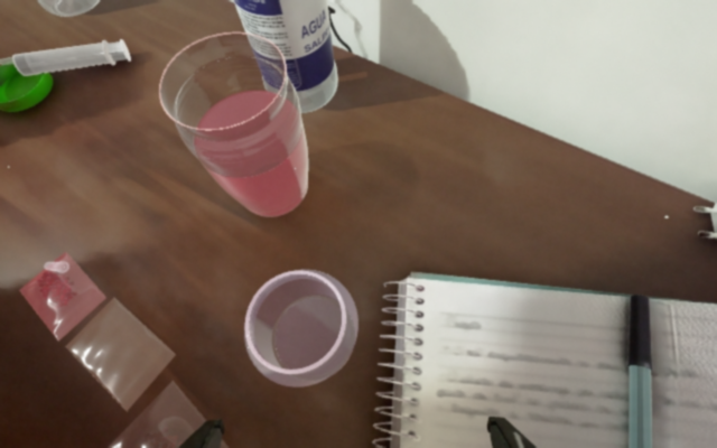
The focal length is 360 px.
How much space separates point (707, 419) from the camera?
19.2 cm

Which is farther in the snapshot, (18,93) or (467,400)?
(18,93)

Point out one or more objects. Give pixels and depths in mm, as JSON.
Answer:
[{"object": "clear plastic syringe", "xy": [95, 56], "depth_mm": 346}, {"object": "teal pen", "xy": [638, 374], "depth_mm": 195}, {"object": "beige plastic bag", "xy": [99, 347], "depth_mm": 244}, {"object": "white spiral notebook", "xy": [511, 370], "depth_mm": 207}, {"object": "pink plastic bag", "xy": [67, 296], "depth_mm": 258}, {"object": "empty translucent jar", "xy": [280, 324], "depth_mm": 245}]

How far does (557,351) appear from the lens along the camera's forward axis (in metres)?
0.21

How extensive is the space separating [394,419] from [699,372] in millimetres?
172

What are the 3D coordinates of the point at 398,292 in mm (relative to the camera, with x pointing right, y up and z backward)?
(28, -48, -251)

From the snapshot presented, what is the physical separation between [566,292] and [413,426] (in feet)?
0.40

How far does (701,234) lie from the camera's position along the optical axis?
0.816ft

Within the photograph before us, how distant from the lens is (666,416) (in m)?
0.19

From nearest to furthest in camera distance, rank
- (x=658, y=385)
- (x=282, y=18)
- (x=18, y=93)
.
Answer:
(x=658, y=385)
(x=282, y=18)
(x=18, y=93)

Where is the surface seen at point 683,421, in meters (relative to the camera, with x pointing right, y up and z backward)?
(0.173, -0.105, -0.192)

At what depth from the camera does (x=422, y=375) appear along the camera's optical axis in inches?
8.18

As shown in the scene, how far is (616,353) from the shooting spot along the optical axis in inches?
8.19

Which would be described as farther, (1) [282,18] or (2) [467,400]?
(1) [282,18]

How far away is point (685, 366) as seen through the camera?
0.666 ft

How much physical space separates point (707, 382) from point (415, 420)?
0.16m

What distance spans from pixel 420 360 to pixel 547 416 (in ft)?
0.24

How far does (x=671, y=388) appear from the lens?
0.653 ft
